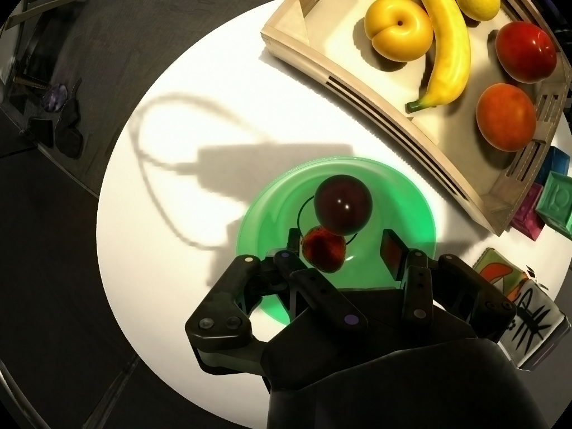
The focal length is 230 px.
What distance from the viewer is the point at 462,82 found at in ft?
0.476

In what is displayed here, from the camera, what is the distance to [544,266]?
245 millimetres

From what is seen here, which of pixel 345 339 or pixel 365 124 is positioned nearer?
pixel 345 339

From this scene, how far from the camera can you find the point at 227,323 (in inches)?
2.83

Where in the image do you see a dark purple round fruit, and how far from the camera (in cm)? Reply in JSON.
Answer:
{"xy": [344, 201], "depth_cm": 17.3}

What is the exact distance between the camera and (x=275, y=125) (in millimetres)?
211

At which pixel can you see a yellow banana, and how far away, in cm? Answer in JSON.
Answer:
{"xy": [447, 84], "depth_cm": 15.0}

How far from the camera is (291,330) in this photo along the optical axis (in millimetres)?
74

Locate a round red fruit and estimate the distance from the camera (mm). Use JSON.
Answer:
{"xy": [508, 69], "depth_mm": 141}

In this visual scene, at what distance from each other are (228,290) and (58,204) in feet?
4.430

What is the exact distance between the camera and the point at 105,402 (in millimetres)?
381

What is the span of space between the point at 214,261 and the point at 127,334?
0.305 meters

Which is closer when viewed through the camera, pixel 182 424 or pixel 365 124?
pixel 365 124

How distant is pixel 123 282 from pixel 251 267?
315mm

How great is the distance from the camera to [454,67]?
140 mm

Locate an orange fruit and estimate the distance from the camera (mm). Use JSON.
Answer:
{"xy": [514, 123], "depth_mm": 127}

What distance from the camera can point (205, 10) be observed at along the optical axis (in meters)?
0.727

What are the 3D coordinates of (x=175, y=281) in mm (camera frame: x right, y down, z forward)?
(-150, 91, 285)

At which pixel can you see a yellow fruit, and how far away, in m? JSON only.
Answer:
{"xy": [413, 36], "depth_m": 0.123}

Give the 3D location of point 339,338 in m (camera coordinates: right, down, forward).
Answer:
(0.017, 0.040, 0.067)

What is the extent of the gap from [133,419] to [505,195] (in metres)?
0.939
